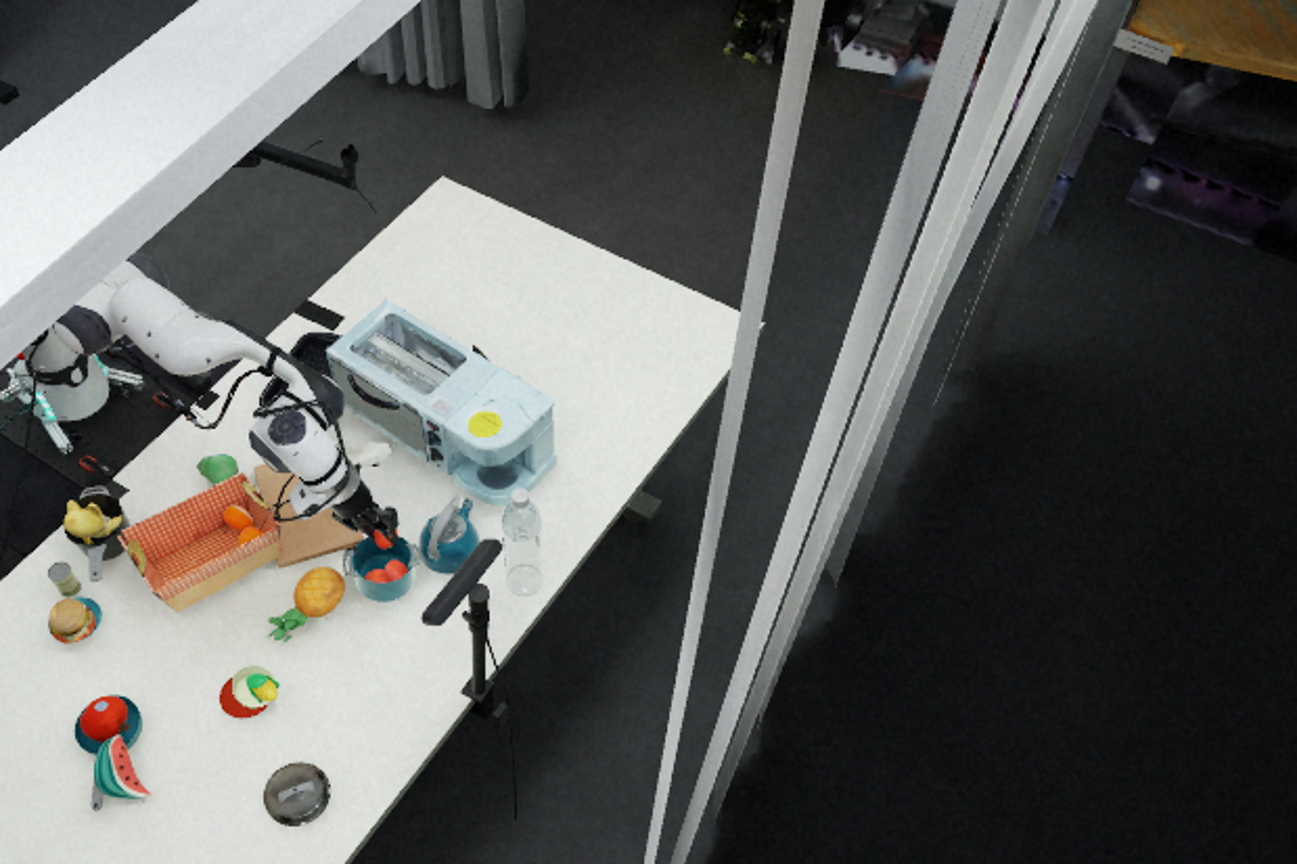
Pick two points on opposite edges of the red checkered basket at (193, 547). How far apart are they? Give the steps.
Physical size ~ 19.2 cm
Edges: (182, 500), (227, 585)
Size in pixels = sqrt((227 - 182)**2 + (585 - 500)**2) = 96 px
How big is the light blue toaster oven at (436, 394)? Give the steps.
Physical size ~ 49.7 cm
Edges: (346, 332), (549, 472)
Size in pixels = sqrt((549 - 346)**2 + (472 - 332)**2) = 247 px
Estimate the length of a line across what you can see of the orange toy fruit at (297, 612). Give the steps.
Physical size ~ 16.8 cm
Edges: (274, 636), (338, 572)
Size in pixels = sqrt((338 - 274)**2 + (636 - 572)**2) = 91 px
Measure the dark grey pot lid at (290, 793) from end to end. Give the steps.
Physical size ~ 11.5 cm
Edges: (263, 793), (330, 793)
Size in pixels = 330 - 263 = 67 px
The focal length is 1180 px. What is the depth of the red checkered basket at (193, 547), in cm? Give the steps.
Depth = focal length * physical size / size in pixels = 1180 * 19.2 / 96 = 236.0 cm
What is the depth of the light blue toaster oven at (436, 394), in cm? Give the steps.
Depth = focal length * physical size / size in pixels = 1180 * 49.7 / 247 = 237.4 cm
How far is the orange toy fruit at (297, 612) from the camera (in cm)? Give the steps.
Depth = focal length * physical size / size in pixels = 1180 * 16.8 / 91 = 217.8 cm
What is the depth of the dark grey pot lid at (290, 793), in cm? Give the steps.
Depth = focal length * physical size / size in pixels = 1180 * 11.5 / 67 = 202.5 cm
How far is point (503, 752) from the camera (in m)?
2.908
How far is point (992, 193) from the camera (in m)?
2.097
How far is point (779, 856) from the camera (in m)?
2.757
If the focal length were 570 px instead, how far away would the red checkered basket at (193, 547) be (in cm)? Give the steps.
Depth = focal length * physical size / size in pixels = 570 * 19.2 / 96 = 114.0 cm
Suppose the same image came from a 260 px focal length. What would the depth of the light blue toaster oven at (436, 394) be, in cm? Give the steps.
Depth = focal length * physical size / size in pixels = 260 * 49.7 / 247 = 52.3 cm
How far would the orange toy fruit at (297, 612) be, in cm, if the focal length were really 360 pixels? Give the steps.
Depth = focal length * physical size / size in pixels = 360 * 16.8 / 91 = 66.5 cm
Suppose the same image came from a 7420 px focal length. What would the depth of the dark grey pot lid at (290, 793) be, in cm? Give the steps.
Depth = focal length * physical size / size in pixels = 7420 * 11.5 / 67 = 1273.6 cm
